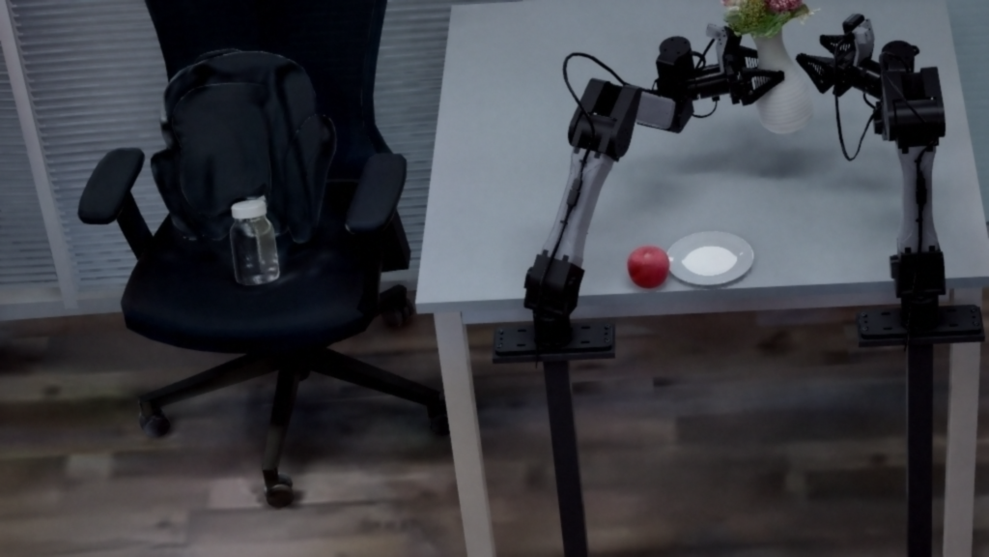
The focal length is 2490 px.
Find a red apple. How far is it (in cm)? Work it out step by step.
Pixel: (654, 270)
Opposite edges: (648, 245), (648, 289)
Size in pixels = 289 - 245 = 44 px
True size ≈ 7.7 cm
Distance from the camera = focal length · true size / size in pixels = 2490 · 7.7 / 44 = 435.8 cm
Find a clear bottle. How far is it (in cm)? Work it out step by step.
Pixel: (246, 240)
Opposite edges: (250, 218), (258, 284)
Size in pixels = √((258 - 250)² + (284 - 218)²) = 66 px
True size ≈ 13.4 cm
Distance from the camera = focal length · true size / size in pixels = 2490 · 13.4 / 66 = 505.5 cm
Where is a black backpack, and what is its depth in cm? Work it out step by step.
Pixel: (248, 150)
Opposite edges: (165, 142), (336, 148)
Size in pixels = √((336 - 165)² + (148 - 142)²) = 171 px
True size ≈ 35.0 cm
Distance from the camera = focal length · true size / size in pixels = 2490 · 35.0 / 171 = 509.6 cm
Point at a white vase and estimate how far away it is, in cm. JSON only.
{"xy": [792, 108], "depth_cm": 447.1}
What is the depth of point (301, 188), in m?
5.042
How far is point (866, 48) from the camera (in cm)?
433.6
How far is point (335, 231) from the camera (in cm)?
509.5
